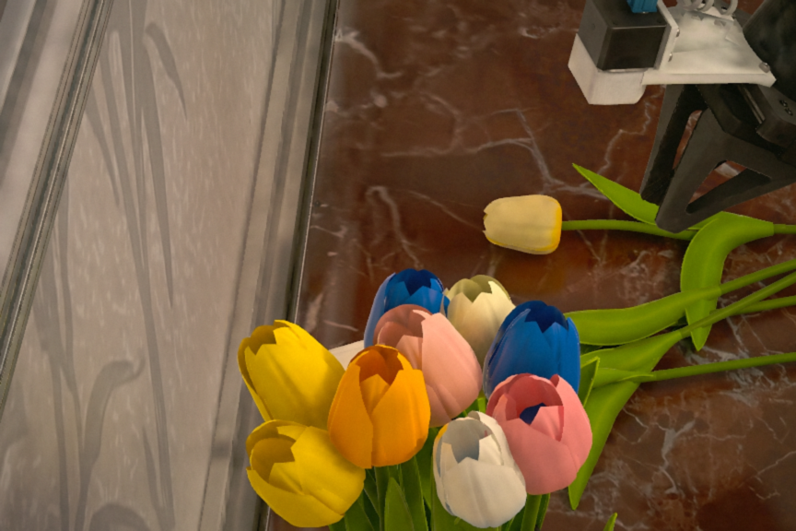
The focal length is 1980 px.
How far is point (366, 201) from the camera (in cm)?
122.6
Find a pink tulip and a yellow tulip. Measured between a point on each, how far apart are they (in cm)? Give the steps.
Pink tulip: pixel (543, 454), depth: about 68.6 cm
Yellow tulip: pixel (290, 454), depth: about 71.1 cm
Gap in the image plane: about 9.0 cm
Depth gap = 71.1 - 68.6 = 2.5 cm
Total distance = sqrt(gap in the image plane^2 + depth gap^2) = sqrt(9.0^2 + 2.5^2) = 9.3 cm
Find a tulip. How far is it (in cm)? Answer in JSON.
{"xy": [616, 328], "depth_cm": 110.8}
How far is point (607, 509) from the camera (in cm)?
104.8
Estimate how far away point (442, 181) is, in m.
1.235
